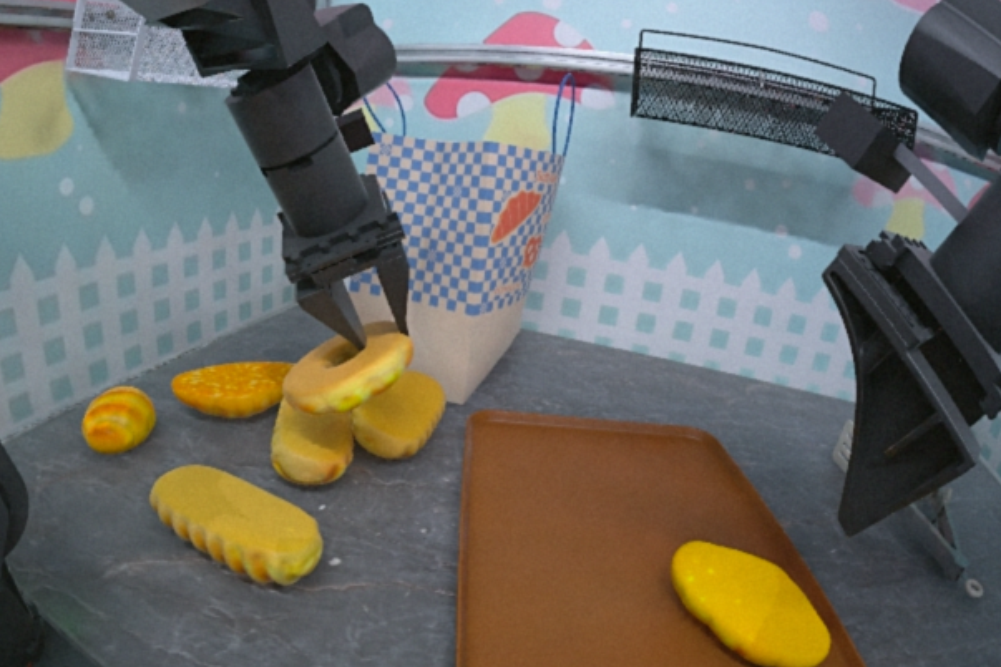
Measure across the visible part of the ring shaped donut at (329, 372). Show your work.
Actual span: about 9.3 cm
Edge pixels: (290, 404), (406, 336)
Span in the image = sqrt((406 - 290)^2 + (404 - 336)^2) = 134 px
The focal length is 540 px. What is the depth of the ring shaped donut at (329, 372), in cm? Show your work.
Depth = focal length * actual span / span in the image = 540 * 9.3 / 134 = 37.5 cm
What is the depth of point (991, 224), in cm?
12.6
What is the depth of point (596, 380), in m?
0.65
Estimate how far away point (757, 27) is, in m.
0.59
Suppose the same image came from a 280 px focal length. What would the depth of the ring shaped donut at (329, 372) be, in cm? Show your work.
Depth = focal length * actual span / span in the image = 280 * 9.3 / 134 = 19.4 cm
